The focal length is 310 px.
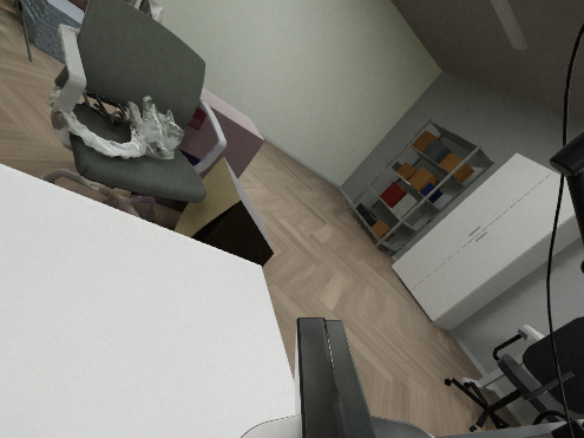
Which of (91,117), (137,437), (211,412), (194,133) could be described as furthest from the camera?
(194,133)

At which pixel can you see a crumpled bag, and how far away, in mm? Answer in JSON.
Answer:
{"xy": [155, 131], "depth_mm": 1149}

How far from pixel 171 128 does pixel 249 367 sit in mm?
1100

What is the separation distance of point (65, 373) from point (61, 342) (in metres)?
0.025

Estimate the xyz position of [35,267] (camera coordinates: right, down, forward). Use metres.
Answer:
(-0.223, 0.043, 0.256)

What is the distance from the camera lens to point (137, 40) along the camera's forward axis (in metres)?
1.170

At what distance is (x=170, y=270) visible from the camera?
0.359m

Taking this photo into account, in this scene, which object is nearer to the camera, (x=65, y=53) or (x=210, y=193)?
(x=65, y=53)

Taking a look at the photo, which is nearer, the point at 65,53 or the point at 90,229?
the point at 90,229

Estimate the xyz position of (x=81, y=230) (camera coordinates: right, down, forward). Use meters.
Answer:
(-0.226, 0.014, 0.320)

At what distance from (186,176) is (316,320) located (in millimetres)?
1264

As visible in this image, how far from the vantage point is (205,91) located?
1757 mm

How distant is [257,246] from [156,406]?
1331 mm

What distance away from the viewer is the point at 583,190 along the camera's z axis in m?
0.401

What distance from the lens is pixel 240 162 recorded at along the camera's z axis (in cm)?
180.4

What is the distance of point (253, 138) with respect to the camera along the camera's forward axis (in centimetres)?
174.5

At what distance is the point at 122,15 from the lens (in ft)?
3.622

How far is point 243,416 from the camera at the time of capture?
272 millimetres
